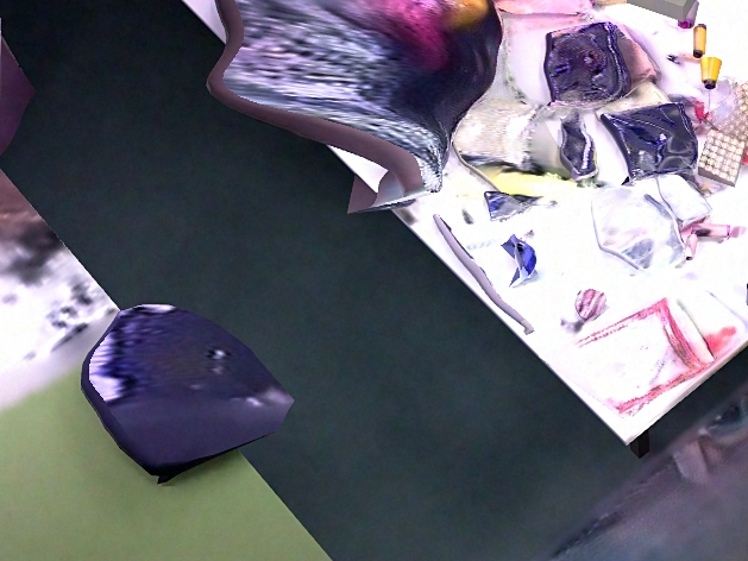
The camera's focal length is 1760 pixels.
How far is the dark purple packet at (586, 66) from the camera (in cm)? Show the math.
Actual size ~ 21.9 cm
Edge pixels: (544, 77), (623, 58)
Apparent size = sqrt((623 - 544)**2 + (77 - 58)**2) = 81 px
Depth = focal length * actual size / apparent size = 1760 * 21.9 / 81 = 475.9 cm
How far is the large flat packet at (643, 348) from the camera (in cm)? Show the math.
Actual size ~ 31.8 cm
Edge pixels: (580, 387), (687, 321)
Apparent size = sqrt((687 - 580)**2 + (387 - 321)**2) = 126 px
Depth = focal length * actual size / apparent size = 1760 * 31.8 / 126 = 444.2 cm
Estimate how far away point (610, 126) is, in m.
4.609
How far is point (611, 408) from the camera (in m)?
4.274
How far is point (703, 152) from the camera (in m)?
4.552
